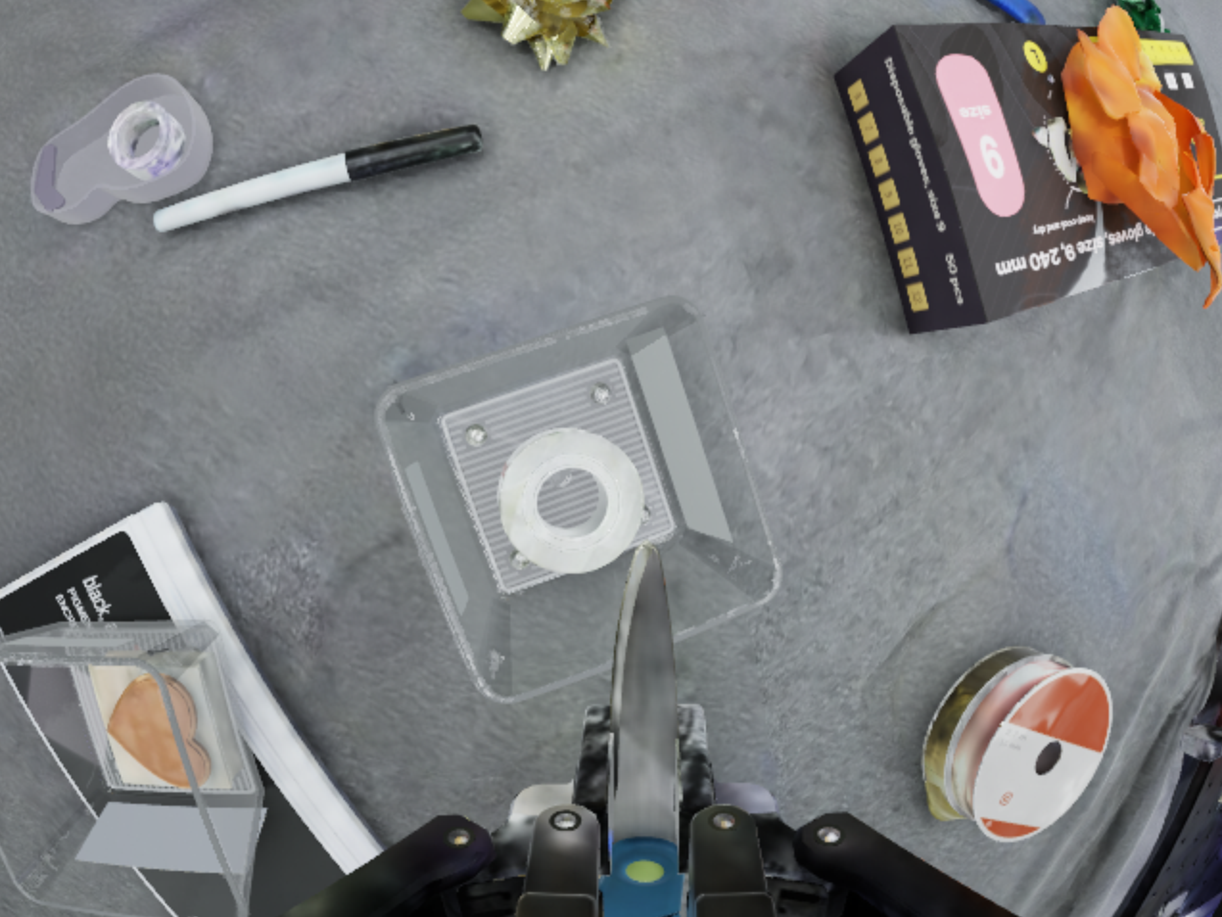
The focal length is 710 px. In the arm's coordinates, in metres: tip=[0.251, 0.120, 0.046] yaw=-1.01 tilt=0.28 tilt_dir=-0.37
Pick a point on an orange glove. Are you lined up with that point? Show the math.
Orange glove: at (1115, 81)
Spot straight below the gripper: (607, 668)
Offset right in the picture ≈ 0.225 m
Offset up in the picture ≈ 0.219 m
Picture right, in the arm's axes = (cos(yaw), sin(yaw)) = (cos(-1.01), sin(-1.01)) = (0.532, -0.847)
Picture up, in the arm's axes = (-sin(yaw), cos(yaw)) = (0.847, 0.532)
Move = offset right × picture right + offset up × picture up = 0.225 × (0.532, -0.847) + 0.219 × (0.847, 0.532) = (0.305, -0.074) m
Target = tip + move = (0.251, 0.120) + (0.305, -0.074) = (0.556, 0.046) m
Length of the move = √(0.305² + (-0.074)²) = 0.314 m
Lined up (within 0.02 m)? 0.314 ≥ 0.02, so no
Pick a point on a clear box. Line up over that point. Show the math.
Clear box: at (50, 770)
Spot straight below the gripper: (607, 668)
Offset right in the picture ≈ -0.217 m
Offset up in the picture ≈ -0.066 m
Picture right, in the arm's axes = (cos(yaw), sin(yaw)) = (cos(-1.01), sin(-1.01)) = (0.532, -0.847)
Picture up, in the arm's axes = (-sin(yaw), cos(yaw)) = (0.847, 0.532)
Move = offset right × picture right + offset up × picture up = -0.217 × (0.532, -0.847) + (-0.066) × (0.847, 0.532) = (-0.171, 0.149) m
Target = tip + move = (0.251, 0.120) + (-0.171, 0.149) = (0.080, 0.269) m
Length of the move = √((-0.171)² + 0.149²) = 0.227 m
Lined up already (within 0.02 m)? 0.227 ≥ 0.02, so no
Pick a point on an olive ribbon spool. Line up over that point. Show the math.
Olive ribbon spool: at (983, 678)
Spot straight below the gripper: (607, 668)
Offset right in the picture ≈ 0.201 m
Offset up in the picture ≈ -0.061 m
Picture right, in the arm's axes = (cos(yaw), sin(yaw)) = (cos(-1.01), sin(-1.01)) = (0.532, -0.847)
Picture up, in the arm's axes = (-sin(yaw), cos(yaw)) = (0.847, 0.532)
Move = offset right × picture right + offset up × picture up = 0.201 × (0.532, -0.847) + (-0.061) × (0.847, 0.532) = (0.055, -0.203) m
Target = tip + move = (0.251, 0.120) + (0.055, -0.203) = (0.306, -0.083) m
Length of the move = √(0.055² + (-0.203)²) = 0.210 m
Lined up already (within 0.02 m)? 0.210 ≥ 0.02, so no
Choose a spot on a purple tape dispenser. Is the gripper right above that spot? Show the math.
Purple tape dispenser: at (93, 171)
Spot straight below the gripper: (607, 668)
Offset right in the picture ≈ -0.213 m
Offset up in the picture ≈ 0.176 m
Picture right, in the arm's axes = (cos(yaw), sin(yaw)) = (cos(-1.01), sin(-1.01)) = (0.532, -0.847)
Picture up, in the arm's axes = (-sin(yaw), cos(yaw)) = (0.847, 0.532)
Move = offset right × picture right + offset up × picture up = -0.213 × (0.532, -0.847) + 0.176 × (0.847, 0.532) = (0.036, 0.274) m
Target = tip + move = (0.251, 0.120) + (0.036, 0.274) = (0.287, 0.394) m
Length of the move = √(0.036² + 0.274²) = 0.276 m
Lined up (within 0.02 m)? 0.276 ≥ 0.02, so no
